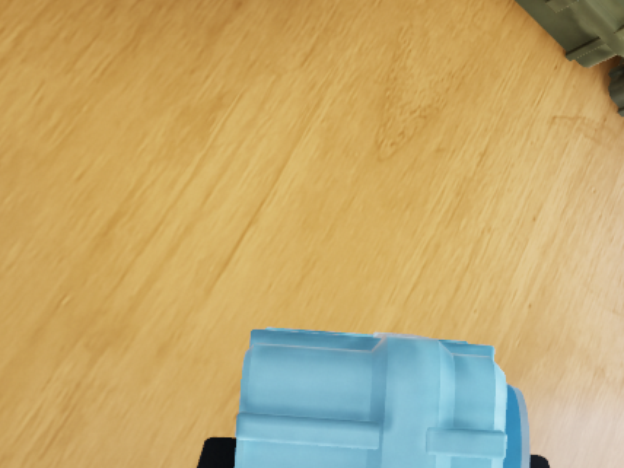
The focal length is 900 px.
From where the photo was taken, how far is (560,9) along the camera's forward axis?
16.81 inches

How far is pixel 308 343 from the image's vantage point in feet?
0.569

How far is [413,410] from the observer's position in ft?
0.515

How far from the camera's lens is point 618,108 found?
1.534ft

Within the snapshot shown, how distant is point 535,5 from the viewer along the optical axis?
44.0 centimetres

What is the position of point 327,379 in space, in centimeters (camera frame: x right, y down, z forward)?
(0.3, 2.6, 16.1)

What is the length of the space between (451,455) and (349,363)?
0.024m

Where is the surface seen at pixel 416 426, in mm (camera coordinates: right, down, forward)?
(18, 34, 157)

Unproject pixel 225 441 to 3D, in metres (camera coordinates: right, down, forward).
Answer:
(-0.017, 0.041, 0.178)

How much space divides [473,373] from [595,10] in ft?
1.012

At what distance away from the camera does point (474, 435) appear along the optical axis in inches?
6.13

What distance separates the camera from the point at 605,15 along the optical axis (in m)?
0.421

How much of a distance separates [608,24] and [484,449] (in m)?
0.321

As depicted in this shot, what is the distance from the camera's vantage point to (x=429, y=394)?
0.516 feet

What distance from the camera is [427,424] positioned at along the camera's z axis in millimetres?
157
